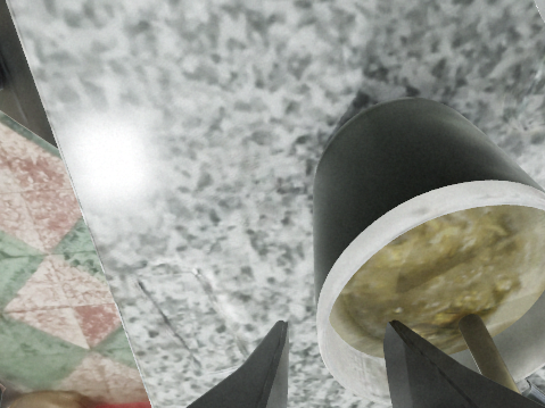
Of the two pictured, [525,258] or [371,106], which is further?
[371,106]

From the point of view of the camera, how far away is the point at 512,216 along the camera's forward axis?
0.401 feet

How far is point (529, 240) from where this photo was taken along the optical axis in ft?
0.42

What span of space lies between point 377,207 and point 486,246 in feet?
0.12

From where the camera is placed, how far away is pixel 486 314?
0.14 m

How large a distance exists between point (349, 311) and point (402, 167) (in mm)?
45

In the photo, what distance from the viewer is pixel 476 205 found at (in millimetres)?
102

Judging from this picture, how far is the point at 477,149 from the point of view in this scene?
12.7cm

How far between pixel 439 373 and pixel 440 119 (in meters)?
0.09

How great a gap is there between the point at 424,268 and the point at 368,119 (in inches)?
2.33

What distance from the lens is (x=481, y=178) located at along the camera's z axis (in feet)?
0.36

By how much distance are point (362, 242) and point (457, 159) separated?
34 mm

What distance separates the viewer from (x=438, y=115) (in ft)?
0.50

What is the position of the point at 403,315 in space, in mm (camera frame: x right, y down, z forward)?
(40, 34, 143)

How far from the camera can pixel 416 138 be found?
13.6cm

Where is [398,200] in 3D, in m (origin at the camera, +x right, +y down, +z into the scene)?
(0.030, -0.001, 0.113)

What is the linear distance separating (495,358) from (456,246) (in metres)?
0.04

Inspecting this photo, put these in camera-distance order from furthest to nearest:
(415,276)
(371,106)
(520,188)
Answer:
1. (371,106)
2. (415,276)
3. (520,188)

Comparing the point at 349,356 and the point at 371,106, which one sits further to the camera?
the point at 371,106

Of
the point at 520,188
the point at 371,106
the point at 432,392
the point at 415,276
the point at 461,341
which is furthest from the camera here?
the point at 371,106

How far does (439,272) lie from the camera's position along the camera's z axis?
0.13 metres

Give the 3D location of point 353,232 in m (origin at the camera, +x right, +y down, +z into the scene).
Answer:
(0.020, 0.007, 0.119)

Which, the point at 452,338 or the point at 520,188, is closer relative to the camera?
the point at 520,188
